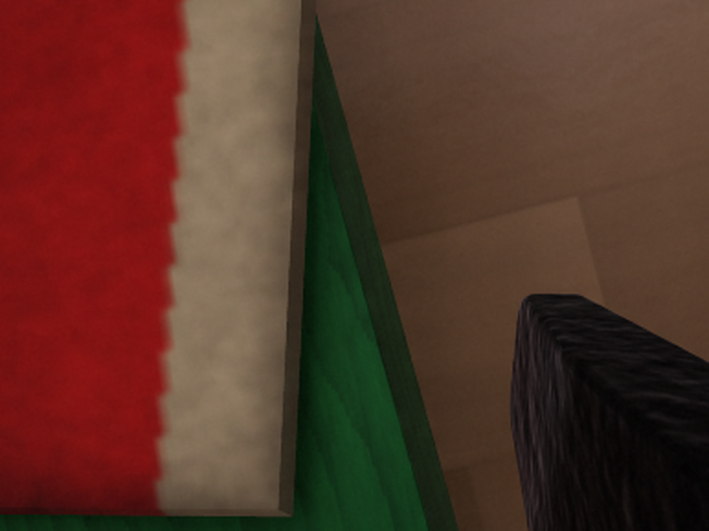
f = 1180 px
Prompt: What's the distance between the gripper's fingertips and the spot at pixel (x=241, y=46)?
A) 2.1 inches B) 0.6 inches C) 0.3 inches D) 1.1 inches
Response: A

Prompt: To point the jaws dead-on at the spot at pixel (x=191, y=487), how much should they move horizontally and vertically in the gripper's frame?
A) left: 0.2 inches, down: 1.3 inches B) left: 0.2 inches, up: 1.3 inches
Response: A

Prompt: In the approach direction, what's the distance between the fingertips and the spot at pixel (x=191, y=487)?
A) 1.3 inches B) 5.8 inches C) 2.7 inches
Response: A

